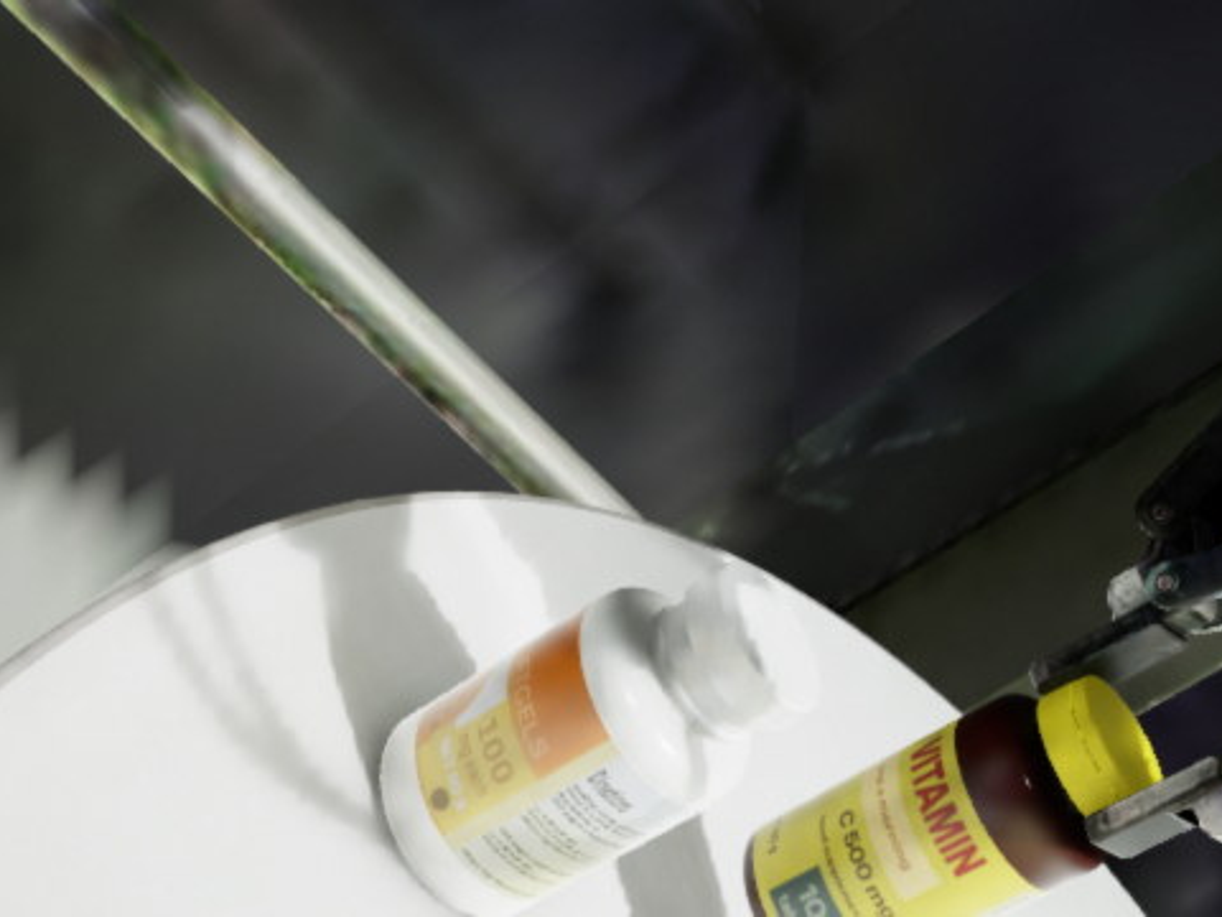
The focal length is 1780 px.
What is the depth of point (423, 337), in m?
0.908
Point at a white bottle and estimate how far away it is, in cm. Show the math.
Pixel: (602, 691)
Edge pixels: (504, 657), (615, 858)
Size in the image = √((615 − 504)² + (858 − 657)²) = 230 px
Actual size ≈ 5.5 cm
Distance from the camera = focal length × actual size / size in the image = 1780 × 5.5 / 230 = 42.6 cm
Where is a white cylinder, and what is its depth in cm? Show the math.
Pixel: (770, 686)
Edge pixels: (710, 571), (793, 720)
Size in the image = √((793 − 710)² + (720 − 571)²) = 171 px
Actual size ≈ 4.0 cm
Distance from the camera = focal length × actual size / size in the image = 1780 × 4.0 / 171 = 41.6 cm
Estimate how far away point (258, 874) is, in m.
0.393
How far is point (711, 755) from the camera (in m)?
0.420
